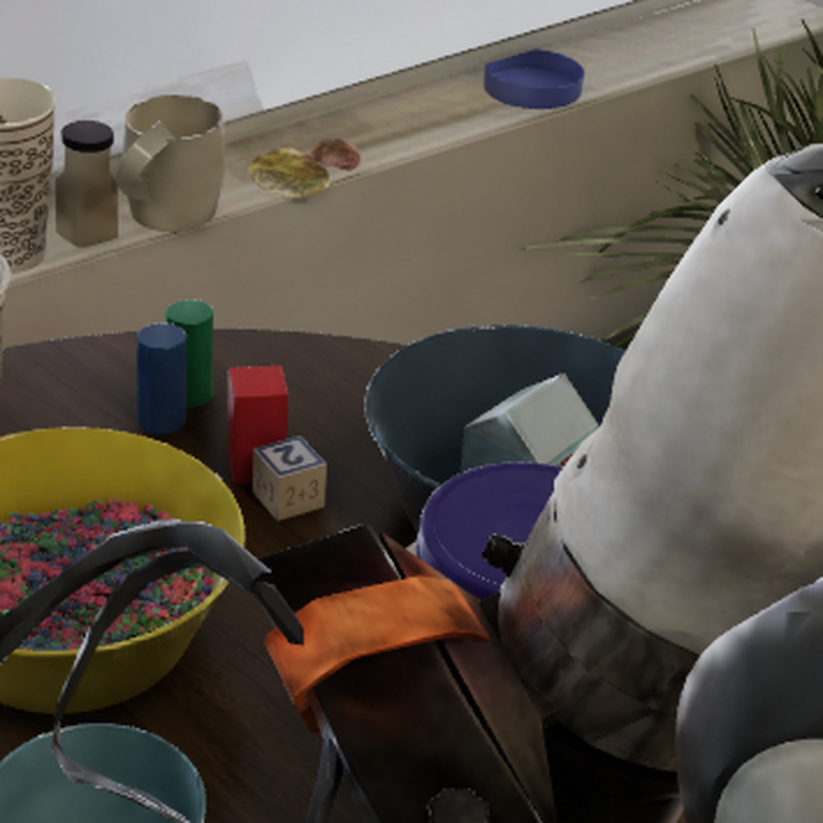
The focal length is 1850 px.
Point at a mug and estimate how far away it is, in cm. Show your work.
Position in the image: (172, 198)
Endpoints: (170, 95), (170, 231)
Size in the image = 231 - 95 = 136 px
Actual size ~ 12.9 cm
Depth = focal length * actual size / size in the image = 1850 * 12.9 / 136 = 175.5 cm
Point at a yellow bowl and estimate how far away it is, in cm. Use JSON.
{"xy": [198, 494], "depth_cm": 93.5}
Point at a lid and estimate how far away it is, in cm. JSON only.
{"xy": [520, 86], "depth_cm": 188.1}
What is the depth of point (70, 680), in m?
0.56
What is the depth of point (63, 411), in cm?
109.6
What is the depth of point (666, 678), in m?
0.50
